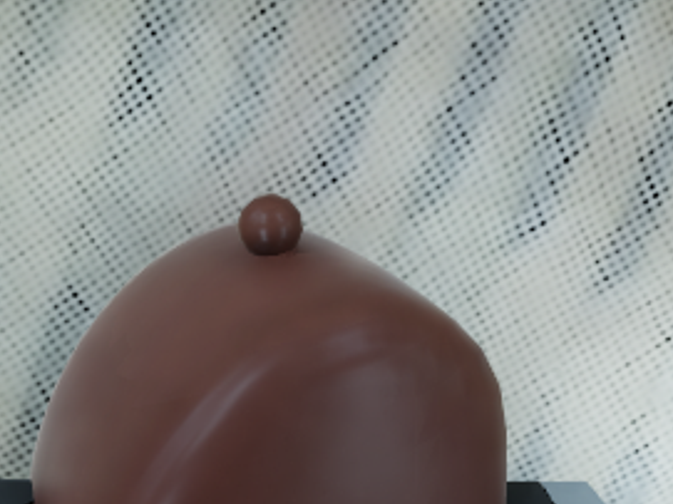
The 3D distance between point (3, 453) and point (639, 105) comes to 10 cm.
The distance from the camera to point (468, 306) comes out to 12 cm.
In this image, the depth of point (3, 453) is roughly 12 cm.
Of point (569, 160) and point (341, 289), the more distant from the viewpoint is point (569, 160).
The distance between the lens and point (366, 28) is 11 cm.
Point (341, 289) and point (468, 306) sit about 5 cm from each other.
